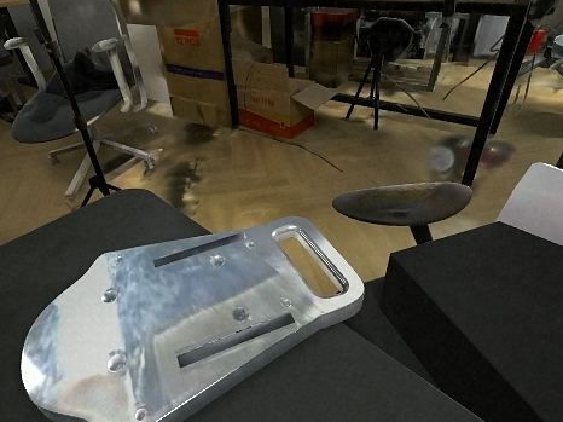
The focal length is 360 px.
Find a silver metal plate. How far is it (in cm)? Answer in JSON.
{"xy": [152, 300], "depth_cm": 31.6}
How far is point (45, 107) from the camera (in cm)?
167.8
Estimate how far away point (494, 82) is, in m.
1.38
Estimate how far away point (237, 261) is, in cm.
34.7
